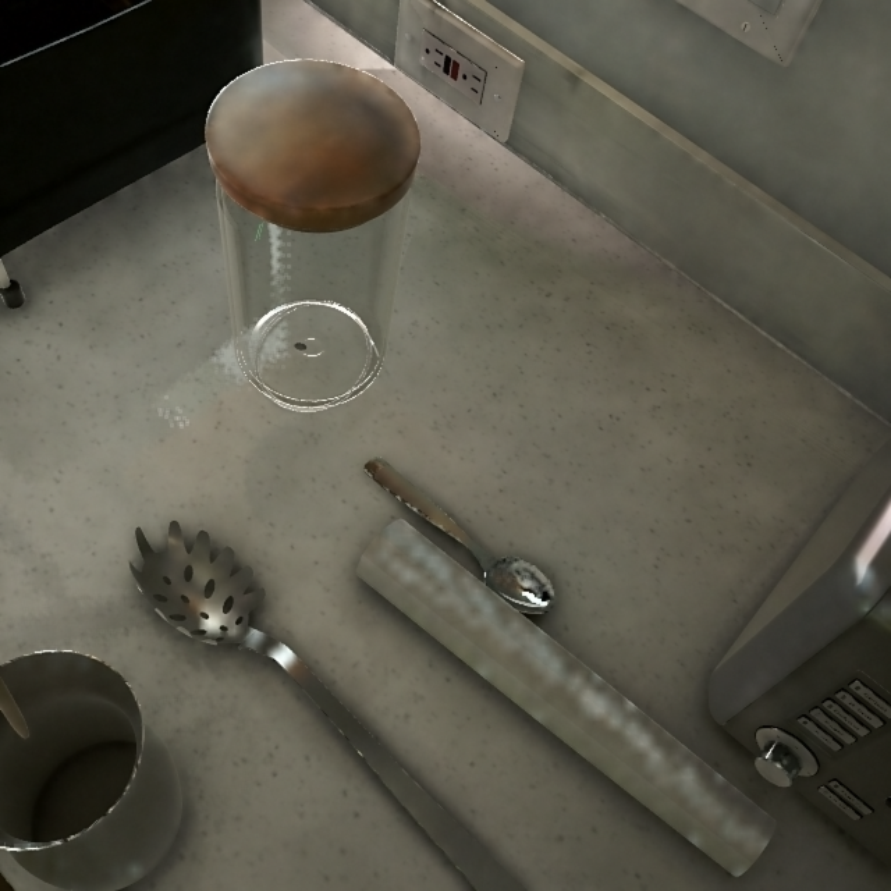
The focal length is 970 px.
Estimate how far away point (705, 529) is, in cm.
67.6
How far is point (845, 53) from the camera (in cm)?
60.3
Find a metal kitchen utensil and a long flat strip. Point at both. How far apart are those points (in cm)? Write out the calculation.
Metal kitchen utensil: pixel (176, 557), depth: about 60.4 cm
Long flat strip: pixel (514, 667), depth: about 57.0 cm
Gap across the image: about 21.7 cm
Depth gap = 60.4 - 57.0 = 3.4 cm
Total distance = sqrt(gap across the image^2 + depth gap^2) = sqrt(21.7^2 + 3.4^2) = 22.0 cm
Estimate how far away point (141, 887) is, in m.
0.52
